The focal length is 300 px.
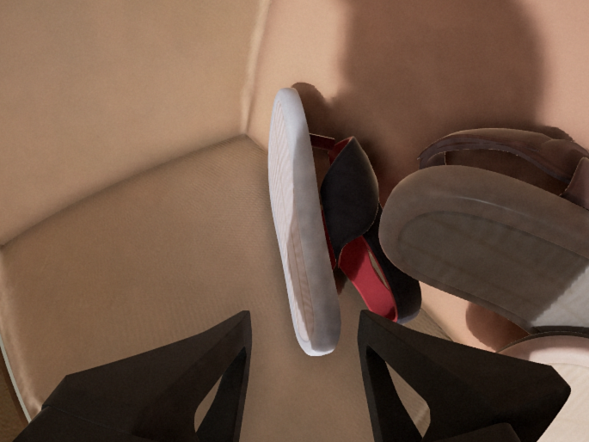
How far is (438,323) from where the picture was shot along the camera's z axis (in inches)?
6.24

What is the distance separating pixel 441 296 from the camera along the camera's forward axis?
0.150 meters

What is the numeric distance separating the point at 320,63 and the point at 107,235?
0.492 ft

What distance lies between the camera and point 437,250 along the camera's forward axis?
8.1cm

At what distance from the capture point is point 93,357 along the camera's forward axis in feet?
0.339

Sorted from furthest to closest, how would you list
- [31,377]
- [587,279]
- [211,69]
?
[211,69], [31,377], [587,279]

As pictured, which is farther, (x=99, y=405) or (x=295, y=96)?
(x=295, y=96)

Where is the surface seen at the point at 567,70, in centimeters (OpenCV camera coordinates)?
(9.9, -5.5, 6.4)

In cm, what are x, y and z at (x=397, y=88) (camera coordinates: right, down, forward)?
(4.7, -6.1, 12.1)

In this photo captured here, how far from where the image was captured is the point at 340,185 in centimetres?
11.9

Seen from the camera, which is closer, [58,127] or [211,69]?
[58,127]

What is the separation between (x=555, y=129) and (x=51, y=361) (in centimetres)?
23.8

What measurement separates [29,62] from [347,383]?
209 mm

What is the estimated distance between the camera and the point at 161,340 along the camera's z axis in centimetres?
11.9

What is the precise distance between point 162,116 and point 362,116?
0.114 m

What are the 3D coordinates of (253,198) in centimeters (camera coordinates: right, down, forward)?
(-2.6, -1.4, 18.1)

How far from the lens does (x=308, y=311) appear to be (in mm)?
111

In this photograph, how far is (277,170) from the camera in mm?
153

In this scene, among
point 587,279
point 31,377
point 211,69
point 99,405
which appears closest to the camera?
point 99,405

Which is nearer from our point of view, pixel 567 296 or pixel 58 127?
pixel 567 296

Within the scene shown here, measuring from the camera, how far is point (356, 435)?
0.370ft

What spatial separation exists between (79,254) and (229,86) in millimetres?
136

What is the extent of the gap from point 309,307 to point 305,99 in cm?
11.7
